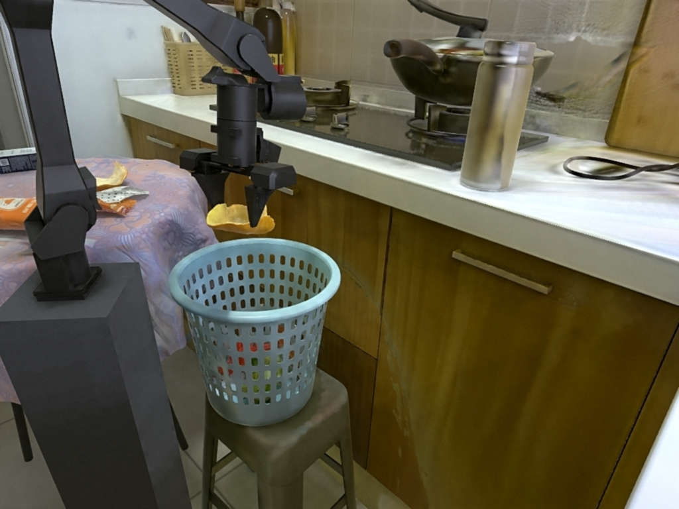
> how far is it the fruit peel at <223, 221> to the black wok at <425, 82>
46.9 centimeters
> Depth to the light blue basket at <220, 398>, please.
78.1 centimeters
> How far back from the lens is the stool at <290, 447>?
77.8 centimeters
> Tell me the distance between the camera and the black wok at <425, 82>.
87.4 centimeters
